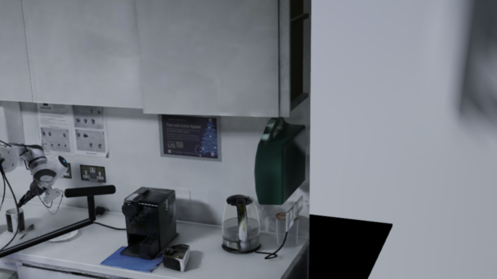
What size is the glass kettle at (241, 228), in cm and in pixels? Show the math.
Actual span ~ 26.6 cm
Edge pixels: (241, 194), (241, 254)
Apparent span = 254 - 194 = 60 px
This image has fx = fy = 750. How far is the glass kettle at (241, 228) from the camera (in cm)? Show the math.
Distance = focal length * actual span / apparent span = 750 * 26.6 / 60 = 332.5 cm
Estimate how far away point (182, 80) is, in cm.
310.3
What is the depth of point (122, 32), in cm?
321.0
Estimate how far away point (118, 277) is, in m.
3.291
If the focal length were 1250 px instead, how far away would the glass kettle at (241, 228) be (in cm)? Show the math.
Distance = focal length * actual span / apparent span = 1250 * 26.6 / 60 = 554.2 cm
